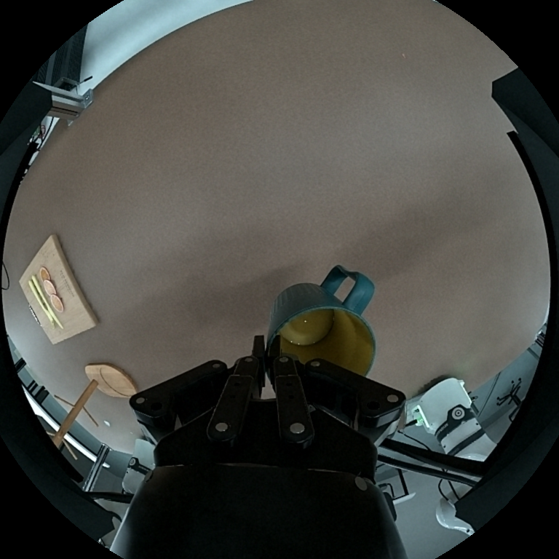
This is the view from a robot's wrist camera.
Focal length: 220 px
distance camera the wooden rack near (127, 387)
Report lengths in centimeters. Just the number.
46.5
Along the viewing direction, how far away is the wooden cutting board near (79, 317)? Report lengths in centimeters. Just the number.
36.8
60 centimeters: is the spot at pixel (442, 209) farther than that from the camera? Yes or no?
No
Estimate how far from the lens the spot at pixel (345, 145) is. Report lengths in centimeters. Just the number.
27.0
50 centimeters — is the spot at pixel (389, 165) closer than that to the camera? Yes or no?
Yes
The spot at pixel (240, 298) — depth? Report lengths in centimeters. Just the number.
36.4
